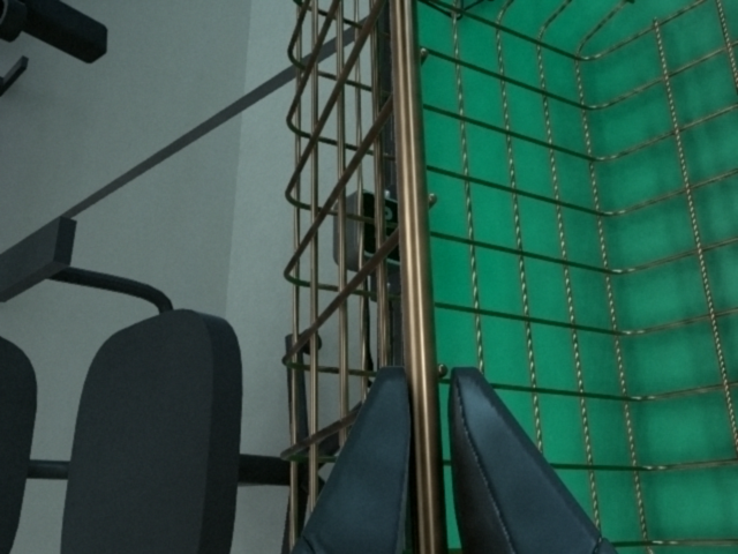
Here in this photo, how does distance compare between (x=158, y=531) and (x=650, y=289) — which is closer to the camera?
(x=650, y=289)

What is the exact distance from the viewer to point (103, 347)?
1.33m

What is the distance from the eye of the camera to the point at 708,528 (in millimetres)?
275

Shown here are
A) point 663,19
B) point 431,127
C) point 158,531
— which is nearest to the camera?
point 663,19

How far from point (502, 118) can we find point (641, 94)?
0.08 metres

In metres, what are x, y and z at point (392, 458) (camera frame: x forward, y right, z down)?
(0.087, 0.003, 0.022)

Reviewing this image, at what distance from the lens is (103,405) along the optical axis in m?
1.27

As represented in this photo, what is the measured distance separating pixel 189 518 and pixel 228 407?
16.1cm

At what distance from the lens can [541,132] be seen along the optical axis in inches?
14.86

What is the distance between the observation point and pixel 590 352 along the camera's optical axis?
0.33 m

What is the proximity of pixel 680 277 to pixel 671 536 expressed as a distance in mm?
106

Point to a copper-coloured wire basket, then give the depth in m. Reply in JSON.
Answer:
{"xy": [426, 416], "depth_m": 0.100}

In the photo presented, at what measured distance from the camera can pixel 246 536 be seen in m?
1.66

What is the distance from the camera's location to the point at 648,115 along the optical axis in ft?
1.10

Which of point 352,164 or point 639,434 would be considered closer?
point 352,164

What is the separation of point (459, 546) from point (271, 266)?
1534 millimetres

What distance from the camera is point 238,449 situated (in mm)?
1042

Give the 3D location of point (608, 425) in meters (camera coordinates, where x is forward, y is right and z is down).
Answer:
(0.313, 0.105, 0.065)
